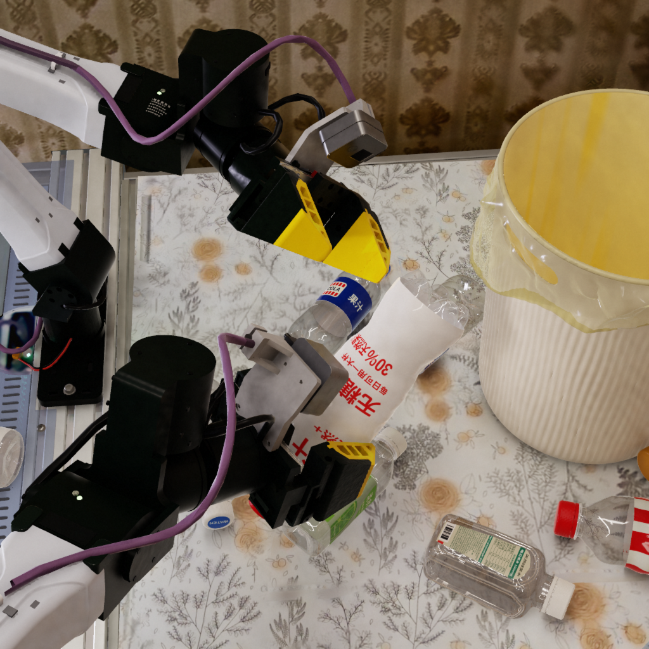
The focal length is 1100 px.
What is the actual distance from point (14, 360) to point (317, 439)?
53.6 cm

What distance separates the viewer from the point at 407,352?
81.2 cm

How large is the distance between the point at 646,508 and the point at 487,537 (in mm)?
163

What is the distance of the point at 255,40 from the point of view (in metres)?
0.91

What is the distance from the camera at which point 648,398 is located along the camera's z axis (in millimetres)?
1049

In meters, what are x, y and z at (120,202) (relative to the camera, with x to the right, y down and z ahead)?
(-0.265, -0.158, 1.426)

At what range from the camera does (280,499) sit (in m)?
0.79

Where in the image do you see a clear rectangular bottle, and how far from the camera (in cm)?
(507, 560), 101.0 cm

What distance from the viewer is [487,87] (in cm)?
145.0

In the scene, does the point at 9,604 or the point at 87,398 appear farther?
the point at 87,398

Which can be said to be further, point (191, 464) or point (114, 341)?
point (114, 341)

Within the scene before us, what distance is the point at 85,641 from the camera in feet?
3.38

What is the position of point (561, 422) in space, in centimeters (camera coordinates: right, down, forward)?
(23.6, 9.8, 109.5)

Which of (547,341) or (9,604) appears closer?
(9,604)

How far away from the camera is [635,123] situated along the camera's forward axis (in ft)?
3.58

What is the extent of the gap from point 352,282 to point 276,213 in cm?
39.6

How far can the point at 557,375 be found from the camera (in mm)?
1044

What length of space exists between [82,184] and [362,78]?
38.9 cm
